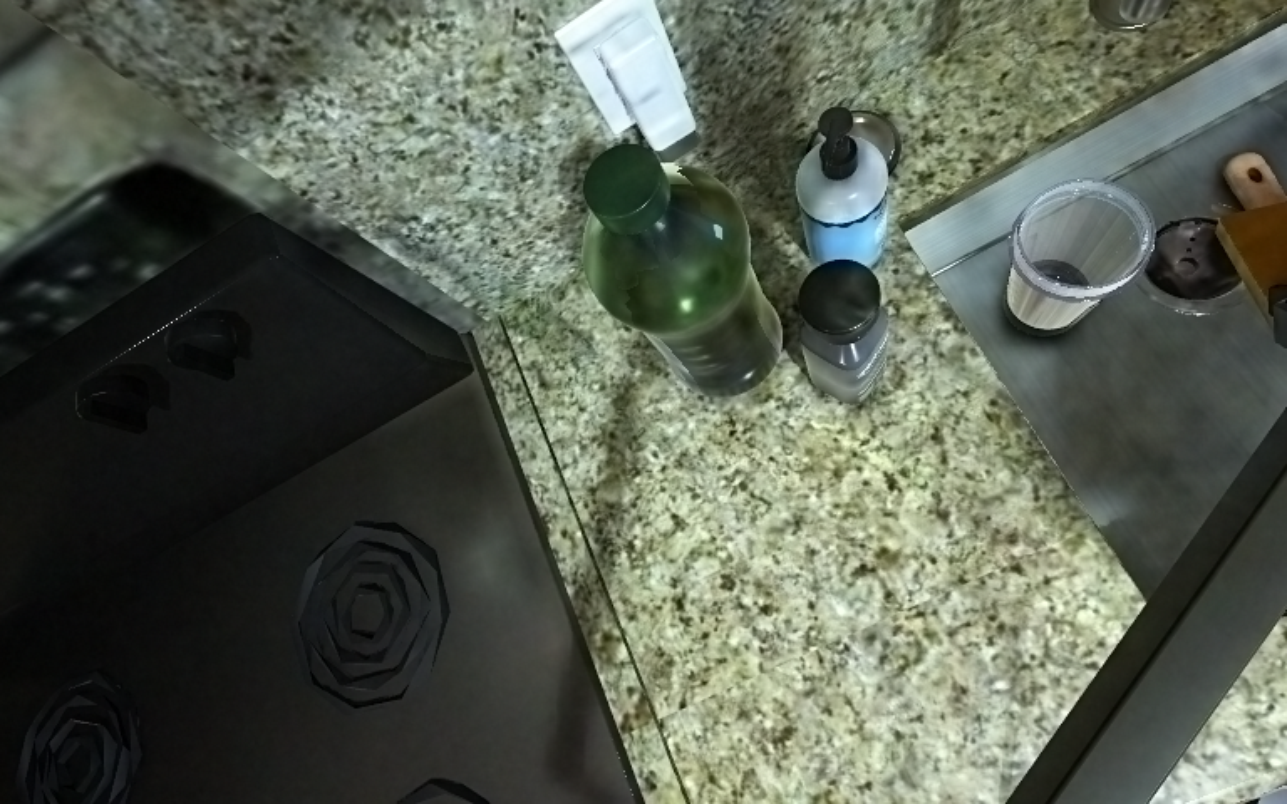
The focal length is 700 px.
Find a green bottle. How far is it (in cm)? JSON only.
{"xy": [684, 287], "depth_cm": 41.8}
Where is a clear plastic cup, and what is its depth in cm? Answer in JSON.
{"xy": [1064, 242], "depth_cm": 65.7}
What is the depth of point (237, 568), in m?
0.736
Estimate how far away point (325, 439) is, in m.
0.665
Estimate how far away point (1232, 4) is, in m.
0.574
